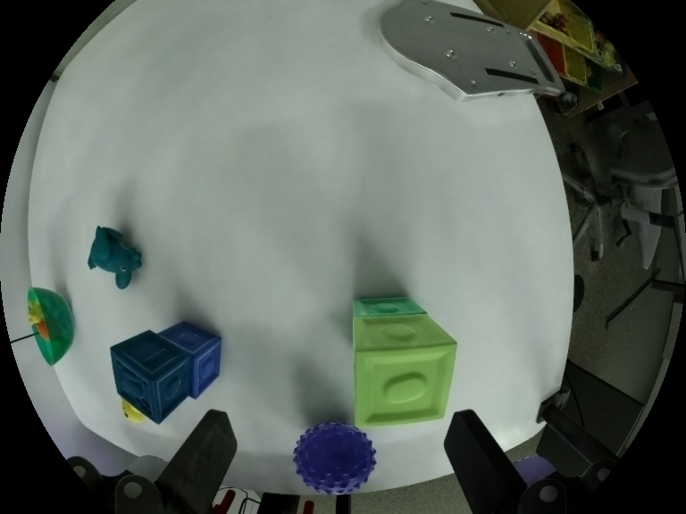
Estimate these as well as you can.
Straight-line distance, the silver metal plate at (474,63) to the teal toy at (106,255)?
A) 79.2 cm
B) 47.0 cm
B) 47.0 cm
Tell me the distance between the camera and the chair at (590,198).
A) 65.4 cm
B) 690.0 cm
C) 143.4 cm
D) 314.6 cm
A) 65.4 cm
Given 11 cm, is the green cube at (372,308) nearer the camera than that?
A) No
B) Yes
A) No
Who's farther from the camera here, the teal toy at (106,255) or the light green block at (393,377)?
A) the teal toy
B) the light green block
A) the teal toy
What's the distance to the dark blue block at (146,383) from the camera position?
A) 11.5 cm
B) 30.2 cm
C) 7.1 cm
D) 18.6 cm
A) 11.5 cm
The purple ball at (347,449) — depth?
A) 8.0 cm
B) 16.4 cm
B) 16.4 cm
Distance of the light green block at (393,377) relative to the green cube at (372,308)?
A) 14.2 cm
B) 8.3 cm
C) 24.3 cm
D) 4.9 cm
B) 8.3 cm
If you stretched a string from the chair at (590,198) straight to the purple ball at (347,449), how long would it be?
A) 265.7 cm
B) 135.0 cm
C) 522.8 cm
B) 135.0 cm
